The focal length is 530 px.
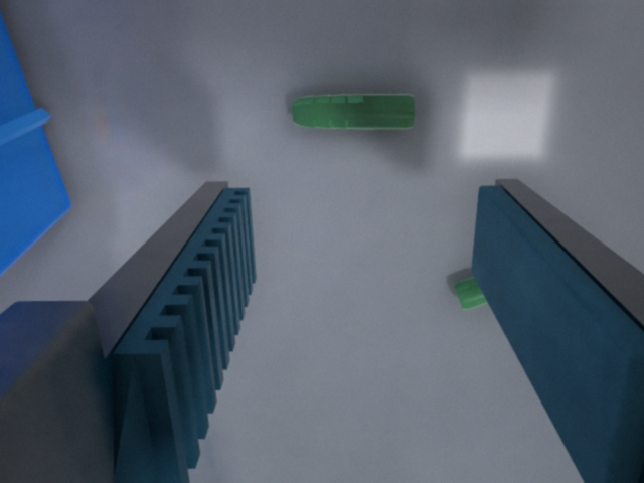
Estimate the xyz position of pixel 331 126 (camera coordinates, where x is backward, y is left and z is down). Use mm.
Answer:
(-106, -2, -23)

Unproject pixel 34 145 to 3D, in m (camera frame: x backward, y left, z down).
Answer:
(-0.110, 0.058, -0.019)

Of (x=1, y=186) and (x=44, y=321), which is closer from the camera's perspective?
(x=44, y=321)

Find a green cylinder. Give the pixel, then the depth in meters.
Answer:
(346, 118), 0.104 meters

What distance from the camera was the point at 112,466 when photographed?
4.3 cm

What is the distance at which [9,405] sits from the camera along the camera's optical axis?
0.03 meters

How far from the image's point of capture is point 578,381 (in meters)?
0.05

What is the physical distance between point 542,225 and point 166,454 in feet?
0.16

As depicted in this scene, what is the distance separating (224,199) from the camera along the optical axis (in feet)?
0.26

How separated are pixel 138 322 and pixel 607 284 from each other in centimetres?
4.4

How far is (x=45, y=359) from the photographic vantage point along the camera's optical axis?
0.03 metres

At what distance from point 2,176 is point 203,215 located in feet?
0.17

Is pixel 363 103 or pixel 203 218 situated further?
pixel 363 103

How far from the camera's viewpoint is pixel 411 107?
0.10 meters

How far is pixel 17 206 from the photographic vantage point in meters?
0.10

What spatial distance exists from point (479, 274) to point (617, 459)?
1.70 inches

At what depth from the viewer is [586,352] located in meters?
0.05

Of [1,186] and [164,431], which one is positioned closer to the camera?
[164,431]
